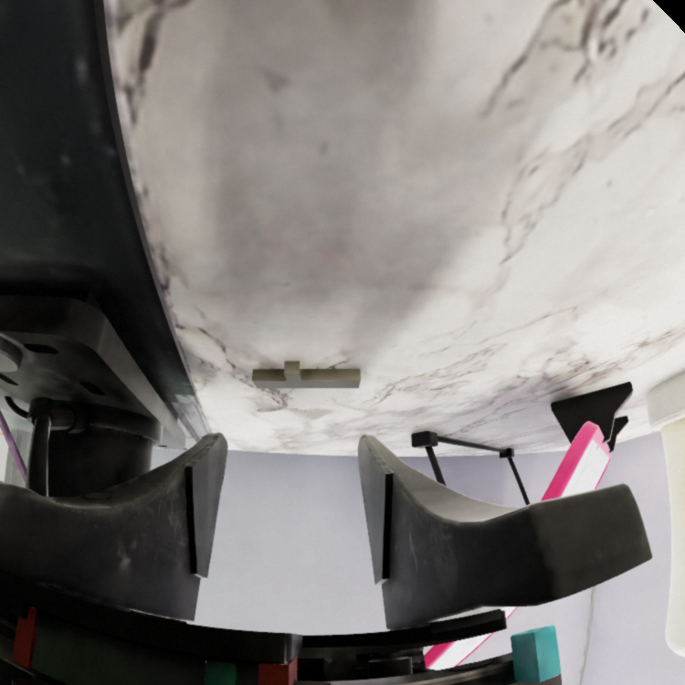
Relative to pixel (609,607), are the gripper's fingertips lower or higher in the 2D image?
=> higher
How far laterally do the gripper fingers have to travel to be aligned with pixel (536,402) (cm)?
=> right by 15.2 cm
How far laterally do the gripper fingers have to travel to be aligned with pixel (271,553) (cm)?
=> left by 4.1 cm
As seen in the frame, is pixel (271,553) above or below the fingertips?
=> below
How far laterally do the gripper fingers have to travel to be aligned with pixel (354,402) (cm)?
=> right by 3.2 cm
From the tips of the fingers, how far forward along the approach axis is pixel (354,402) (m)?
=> roughly 0.038 m
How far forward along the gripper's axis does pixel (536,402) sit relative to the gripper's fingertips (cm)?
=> roughly 3.7 cm
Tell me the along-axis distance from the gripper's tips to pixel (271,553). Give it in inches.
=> roughly 1.4 in
